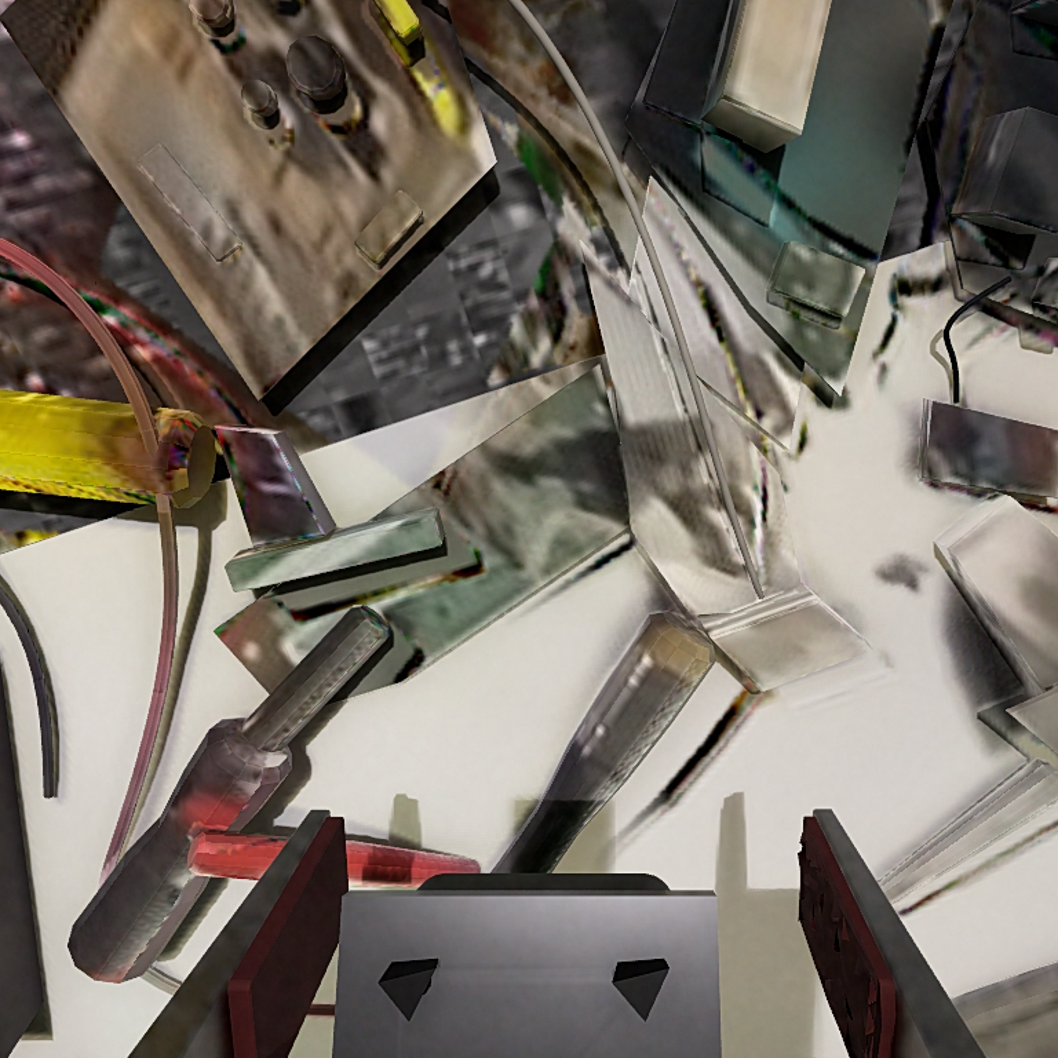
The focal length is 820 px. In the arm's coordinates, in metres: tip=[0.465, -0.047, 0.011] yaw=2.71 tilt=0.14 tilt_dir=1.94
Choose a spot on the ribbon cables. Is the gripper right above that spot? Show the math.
Ribbon cables: at (747, 553)
Where the gripper would land: (551, 677)
Error right in the picture ≈ 0.051 m
Error up in the picture ≈ 0.038 m
Picture right, in the arm's axes = (cos(yaw), sin(yaw)) = (cos(2.71), sin(2.71)) = (-0.908, 0.418)
Picture up, in the arm's axes = (-sin(yaw), cos(yaw)) = (-0.418, -0.908)
Move = error right * picture right + error up * picture up = 0.051 * (-0.908, 0.418) + 0.038 * (-0.418, -0.908) = (-0.062, -0.013) m
Target = tip + move = (0.465, -0.047) + (-0.062, -0.013) = (0.403, -0.060) m
Distance to move = sqrt((-0.062)^2 + (-0.013)^2) = 0.063 m
Lined up (within 0.02 m)? 0.063 >= 0.02, so no
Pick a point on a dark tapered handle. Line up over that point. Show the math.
Dark tapered handle: at (675, 659)
Where the gripper would land: (551, 677)
Error right in the picture ≈ 0.031 m
Error up in the picture ≈ 0.014 m
Picture right, in the arm's axes = (cos(yaw), sin(yaw)) = (cos(2.71), sin(2.71)) = (-0.908, 0.418)
Picture up, in the arm's axes = (-sin(yaw), cos(yaw)) = (-0.418, -0.908)
Move = error right * picture right + error up * picture up = 0.031 * (-0.908, 0.418) + 0.014 * (-0.418, -0.908) = (-0.034, 0.000) m
Target = tip + move = (0.465, -0.047) + (-0.034, 0.000) = (0.431, -0.047) m
Distance to move = sqrt((-0.034)^2 + 0.000^2) = 0.034 m
Lined up already (within 0.02 m)? 0.034 >= 0.02, so no
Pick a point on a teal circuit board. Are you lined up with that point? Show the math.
Teal circuit board: at (726, 81)
Where the gripper would land: (551, 677)
Error right in the picture ≈ 0.035 m
Error up in the picture ≈ 0.141 m
Picture right, in the arm's axes = (cos(yaw), sin(yaw)) = (cos(2.71), sin(2.71)) = (-0.908, 0.418)
Picture up, in the arm's axes = (-sin(yaw), cos(yaw)) = (-0.418, -0.908)
Move = error right * picture right + error up * picture up = 0.035 * (-0.908, 0.418) + 0.141 * (-0.418, -0.908) = (-0.091, -0.113) m
Target = tip + move = (0.465, -0.047) + (-0.091, -0.113) = (0.374, -0.160) m
Distance to move = sqrt((-0.091)^2 + (-0.113)^2) = 0.145 m
Lined up (within 0.02 m)? 0.145 >= 0.02, so no
